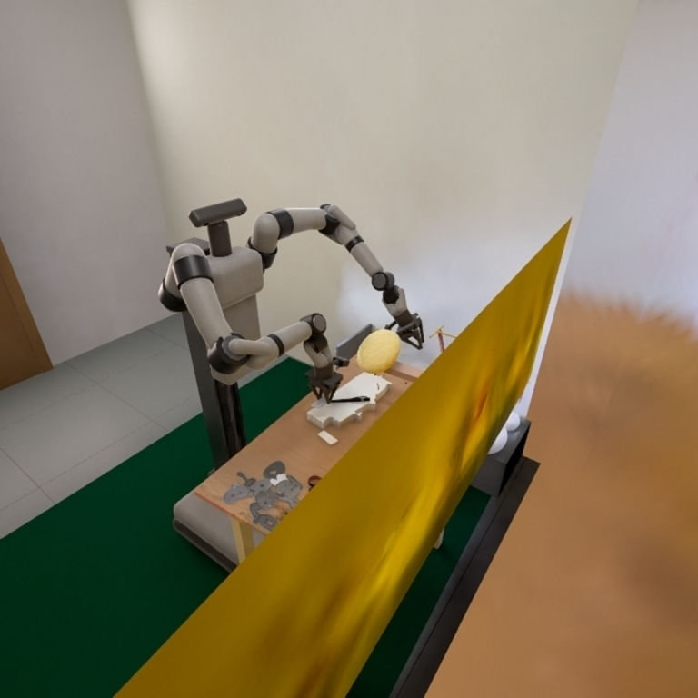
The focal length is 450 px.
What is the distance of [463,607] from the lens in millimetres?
1652

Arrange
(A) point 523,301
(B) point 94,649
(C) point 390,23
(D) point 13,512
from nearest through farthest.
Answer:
1. (A) point 523,301
2. (B) point 94,649
3. (C) point 390,23
4. (D) point 13,512

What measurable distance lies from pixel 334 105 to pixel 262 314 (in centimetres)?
145.0

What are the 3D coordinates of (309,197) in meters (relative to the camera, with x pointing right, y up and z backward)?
(-0.214, 0.820, -2.433)

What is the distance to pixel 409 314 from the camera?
149.7 cm

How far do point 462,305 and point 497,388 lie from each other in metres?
0.892

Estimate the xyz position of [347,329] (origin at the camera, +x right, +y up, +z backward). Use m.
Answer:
(-0.008, 0.117, -2.684)

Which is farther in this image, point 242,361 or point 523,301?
point 523,301

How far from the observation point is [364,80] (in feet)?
6.467

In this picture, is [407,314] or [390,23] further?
[390,23]

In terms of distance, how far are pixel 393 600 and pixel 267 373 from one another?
204.1 cm

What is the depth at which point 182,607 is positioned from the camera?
1.645 metres

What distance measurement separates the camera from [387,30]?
1.826m

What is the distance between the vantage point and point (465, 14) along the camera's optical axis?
1639 millimetres

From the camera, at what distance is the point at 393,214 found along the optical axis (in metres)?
2.168

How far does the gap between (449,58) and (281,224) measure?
3.400 feet

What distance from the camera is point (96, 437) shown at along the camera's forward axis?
7.936 ft
